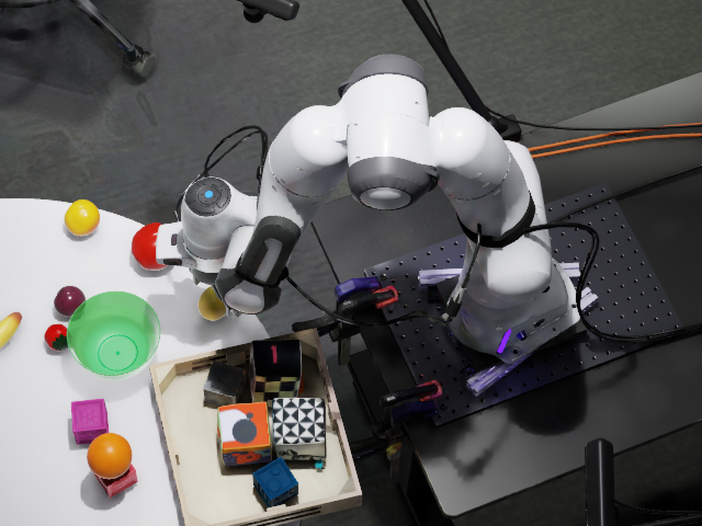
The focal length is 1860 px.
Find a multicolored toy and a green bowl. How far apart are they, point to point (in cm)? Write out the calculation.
Multicolored toy: at (238, 447), depth ~ 294.3 cm
Green bowl: at (99, 324), depth ~ 310.4 cm
Offset in the image plane ~ 30.8 cm
Depth offset = 310.4 - 294.3 = 16.1 cm
Straight-line distance = sqrt(offset in the image plane**2 + depth offset**2) = sqrt(30.8**2 + 16.1**2) = 34.8 cm
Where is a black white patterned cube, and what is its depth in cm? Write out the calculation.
Pixel: (303, 425)
Edge pixels: (299, 398), (299, 459)
Size in the image = 459 - 398 = 61 px
True size ~ 10.1 cm
Depth = focal length * true size / size in the image = 1860 * 10.1 / 61 = 308.0 cm
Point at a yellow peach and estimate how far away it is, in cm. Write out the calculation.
Pixel: (78, 217)
Edge pixels: (69, 231), (95, 205)
Size in the image = sqrt((95 - 69)**2 + (231 - 205)**2) = 37 px
True size ~ 6.3 cm
Depth = focal length * true size / size in the image = 1860 * 6.3 / 37 = 316.7 cm
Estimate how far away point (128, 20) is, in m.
4.292
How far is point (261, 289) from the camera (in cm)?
275.9
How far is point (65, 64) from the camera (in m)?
4.234
